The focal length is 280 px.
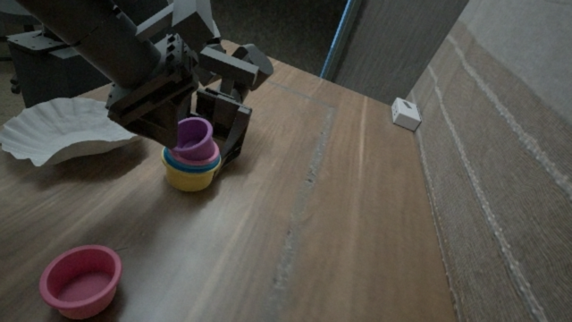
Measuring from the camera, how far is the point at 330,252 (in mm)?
426

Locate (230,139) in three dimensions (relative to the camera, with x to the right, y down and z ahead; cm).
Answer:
(-9.2, -3.4, 46.3)

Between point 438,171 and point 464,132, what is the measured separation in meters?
0.101

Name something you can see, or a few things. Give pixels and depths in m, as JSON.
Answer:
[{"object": "blue cup", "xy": [202, 170], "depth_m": 0.408}, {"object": "white coffee filter", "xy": [76, 128], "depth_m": 0.461}, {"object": "purple cup", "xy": [200, 139], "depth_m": 0.447}, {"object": "white box", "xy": [410, 115], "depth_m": 0.877}, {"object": "pink cup", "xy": [64, 284], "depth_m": 0.286}]

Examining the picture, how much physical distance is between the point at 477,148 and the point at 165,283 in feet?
1.926

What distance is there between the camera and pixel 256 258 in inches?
14.98

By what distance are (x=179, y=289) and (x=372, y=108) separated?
0.812 metres

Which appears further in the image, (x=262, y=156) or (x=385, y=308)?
(x=262, y=156)

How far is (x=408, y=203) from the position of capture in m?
0.584

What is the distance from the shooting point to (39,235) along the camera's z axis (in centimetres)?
32.2

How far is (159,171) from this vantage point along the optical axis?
17.75 inches

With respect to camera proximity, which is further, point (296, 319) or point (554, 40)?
point (554, 40)

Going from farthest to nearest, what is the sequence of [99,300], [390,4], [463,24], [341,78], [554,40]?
[341,78]
[390,4]
[463,24]
[554,40]
[99,300]

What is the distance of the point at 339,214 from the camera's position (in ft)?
1.630

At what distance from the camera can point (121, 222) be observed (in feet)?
1.195

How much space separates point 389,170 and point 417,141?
24.4 centimetres

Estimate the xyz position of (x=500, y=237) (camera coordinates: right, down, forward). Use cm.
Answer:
(31.4, 11.2, 41.3)

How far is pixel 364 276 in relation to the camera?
41.0 centimetres
